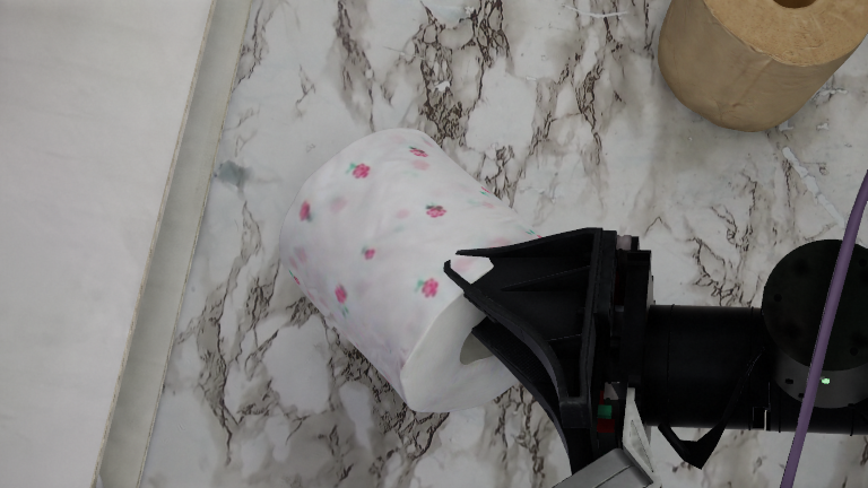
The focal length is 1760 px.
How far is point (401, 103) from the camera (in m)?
1.107
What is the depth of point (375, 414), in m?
1.049
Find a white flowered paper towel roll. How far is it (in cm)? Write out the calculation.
Location: (359, 220)
Edge pixels: (348, 339), (499, 199)
Apparent size = √((499 - 348)² + (339 - 199)²) = 206 px
Real size ≈ 10.5 cm
Distance from the camera = focal length · real size / apparent size = 1760 · 10.5 / 206 = 89.7 cm
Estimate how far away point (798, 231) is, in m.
1.123
